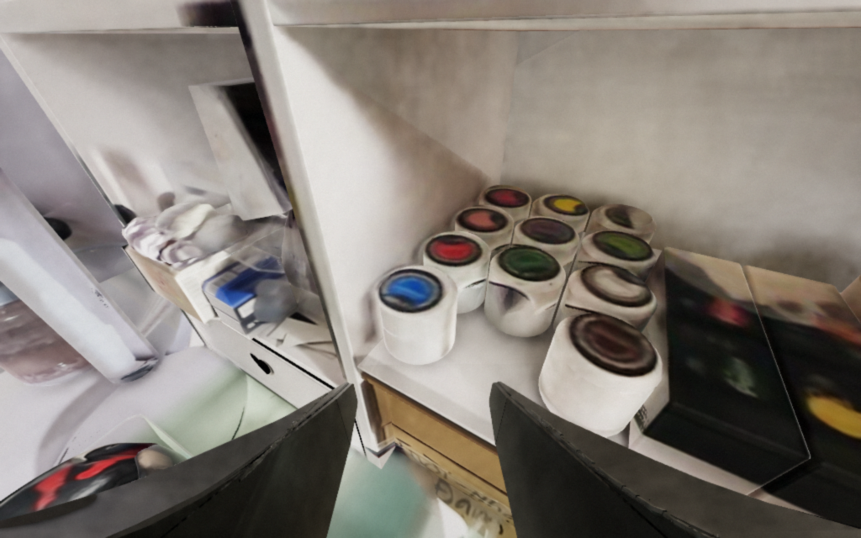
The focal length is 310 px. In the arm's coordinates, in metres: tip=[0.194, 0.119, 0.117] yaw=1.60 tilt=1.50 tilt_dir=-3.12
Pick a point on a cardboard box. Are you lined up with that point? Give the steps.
Cardboard box: at (487, 498)
Going straight down, the gripper lands at: (427, 523)
Gap right in the image: about 0.038 m
Gap up in the image: about 0.008 m
Image right, in the arm's axes = (cos(yaw), sin(yaw)) = (cos(1.60), sin(1.60)) = (-0.029, 1.000)
Image up, in the arm's axes = (-sin(yaw), cos(yaw)) = (-1.000, -0.029)
Move = gap right * image right + gap up * image up = 0.038 * (-0.029, 1.000) + 0.008 * (-1.000, -0.029) = (-0.009, 0.038) m
New position = tip + move = (0.194, 0.119) + (-0.009, 0.038) = (0.185, 0.157) m
Length of the move = sqrt((-0.009)^2 + 0.038^2) = 0.039 m
Lined up (within 0.02 m)? 0.039 >= 0.02, so no
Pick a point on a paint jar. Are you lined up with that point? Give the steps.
Paint jar: at (414, 290)
Going straight down, the gripper lands at: (427, 523)
Gap right in the image: about -0.004 m
Gap up in the image: about 0.043 m
Image right, in the arm's axes = (cos(yaw), sin(yaw)) = (cos(1.60), sin(1.60)) = (-0.029, 1.000)
Image up, in the arm's axes = (-sin(yaw), cos(yaw)) = (-1.000, -0.029)
Move = gap right * image right + gap up * image up = -0.004 * (-0.029, 1.000) + 0.043 * (-1.000, -0.029) = (-0.043, -0.005) m
New position = tip + move = (0.194, 0.119) + (-0.043, -0.005) = (0.151, 0.114) m
Length of the move = sqrt((-0.043)^2 + (-0.005)^2) = 0.043 m
Lined up (within 0.02 m)? 0.043 >= 0.02, so no
